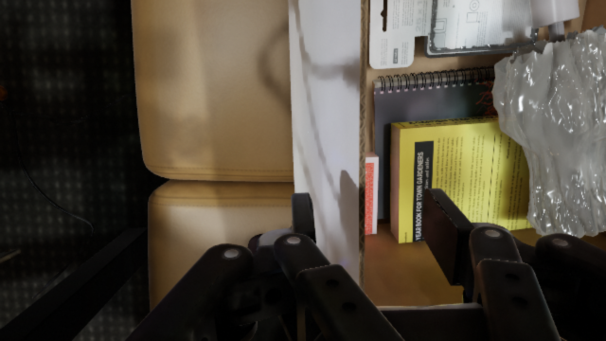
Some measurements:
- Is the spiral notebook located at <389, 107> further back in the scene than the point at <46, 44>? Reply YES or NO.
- NO
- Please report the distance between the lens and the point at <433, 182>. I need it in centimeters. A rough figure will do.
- Around 43 cm
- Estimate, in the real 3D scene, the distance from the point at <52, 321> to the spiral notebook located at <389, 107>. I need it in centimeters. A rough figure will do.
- Around 56 cm
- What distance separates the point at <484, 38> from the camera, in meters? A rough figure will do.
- Around 0.41 m
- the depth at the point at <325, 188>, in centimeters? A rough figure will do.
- Around 27 cm
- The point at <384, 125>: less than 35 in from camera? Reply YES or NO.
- YES
